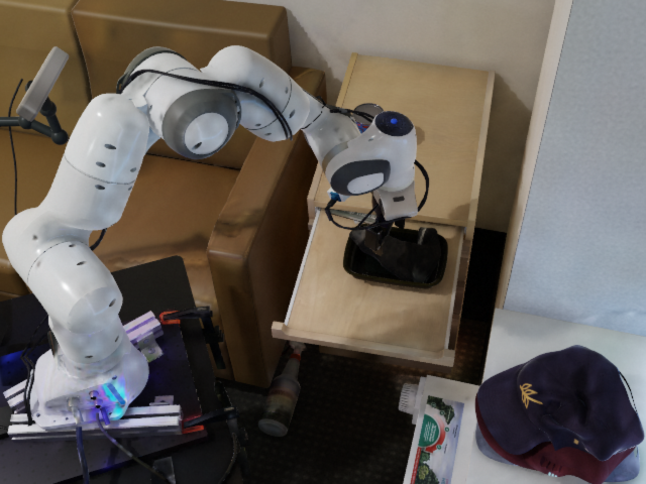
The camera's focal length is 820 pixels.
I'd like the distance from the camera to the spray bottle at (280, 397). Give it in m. 2.34 m.
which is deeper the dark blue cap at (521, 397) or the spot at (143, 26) The spot at (143, 26).
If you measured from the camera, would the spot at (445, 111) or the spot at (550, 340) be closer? The spot at (550, 340).
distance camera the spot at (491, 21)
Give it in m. 2.08 m.
